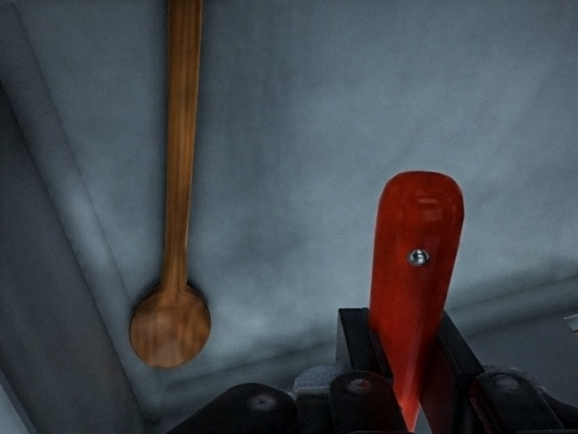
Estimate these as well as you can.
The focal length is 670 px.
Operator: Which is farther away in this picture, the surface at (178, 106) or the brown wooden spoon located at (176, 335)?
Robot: brown wooden spoon located at (176, 335)
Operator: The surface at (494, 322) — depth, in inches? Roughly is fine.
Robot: 16
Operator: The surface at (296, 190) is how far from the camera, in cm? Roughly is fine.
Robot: 33
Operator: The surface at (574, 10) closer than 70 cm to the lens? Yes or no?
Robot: Yes
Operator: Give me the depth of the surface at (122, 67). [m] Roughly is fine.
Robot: 0.29
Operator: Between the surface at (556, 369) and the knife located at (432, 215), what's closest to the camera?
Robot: knife located at (432, 215)
